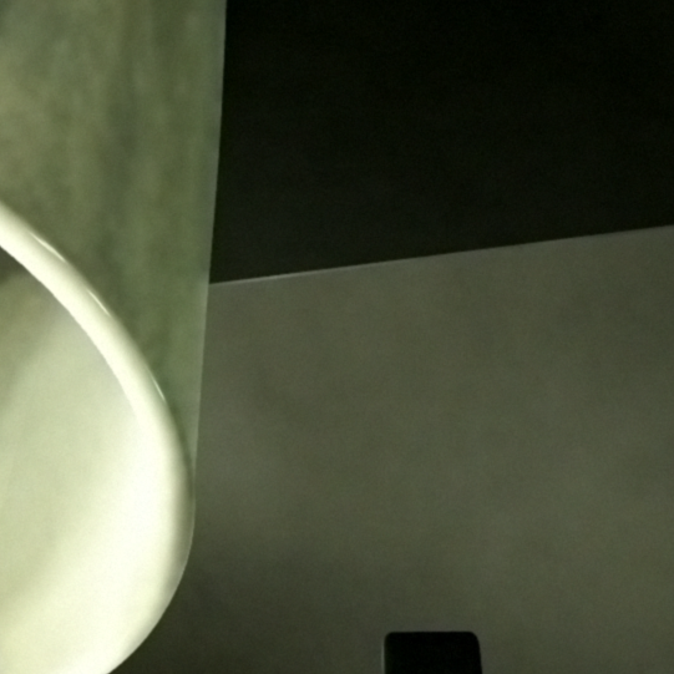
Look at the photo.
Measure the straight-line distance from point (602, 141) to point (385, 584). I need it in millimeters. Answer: 1263
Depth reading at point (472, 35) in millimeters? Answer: 211
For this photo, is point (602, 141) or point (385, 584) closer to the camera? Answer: point (602, 141)
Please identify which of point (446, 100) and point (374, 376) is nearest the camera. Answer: point (446, 100)
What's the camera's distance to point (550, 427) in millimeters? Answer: 1290
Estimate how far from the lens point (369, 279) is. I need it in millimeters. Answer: 1189
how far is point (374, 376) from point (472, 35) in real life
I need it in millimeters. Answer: 1055
